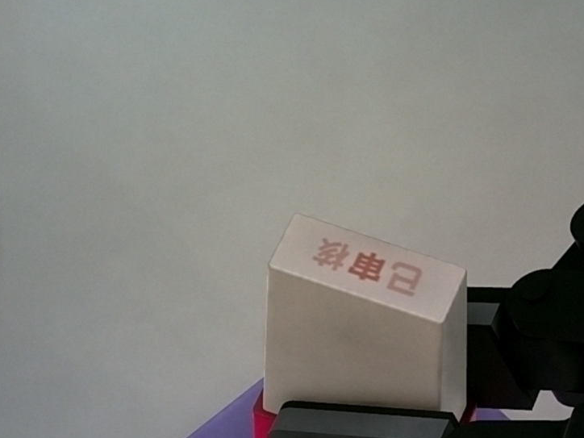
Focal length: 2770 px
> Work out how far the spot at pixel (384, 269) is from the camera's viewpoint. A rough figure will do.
47 cm
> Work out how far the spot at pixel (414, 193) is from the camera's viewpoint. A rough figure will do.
65 cm
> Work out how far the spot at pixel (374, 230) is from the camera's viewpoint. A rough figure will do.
65 cm
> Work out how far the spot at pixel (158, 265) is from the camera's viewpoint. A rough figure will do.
64 cm
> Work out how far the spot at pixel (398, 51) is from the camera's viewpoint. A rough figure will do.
68 cm
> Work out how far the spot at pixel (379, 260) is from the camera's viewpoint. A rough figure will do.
47 cm
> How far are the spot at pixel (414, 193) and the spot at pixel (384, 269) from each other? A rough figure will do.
19 cm
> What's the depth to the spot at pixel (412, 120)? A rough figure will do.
67 cm
